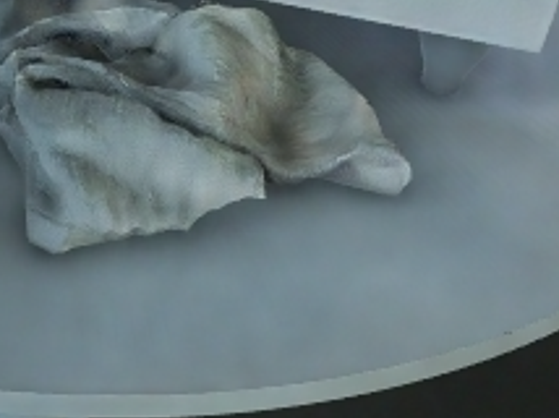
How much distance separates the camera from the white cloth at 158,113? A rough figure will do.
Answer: 28 inches
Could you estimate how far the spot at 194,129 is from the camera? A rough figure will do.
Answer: 28 inches
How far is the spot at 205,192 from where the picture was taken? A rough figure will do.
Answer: 28 inches
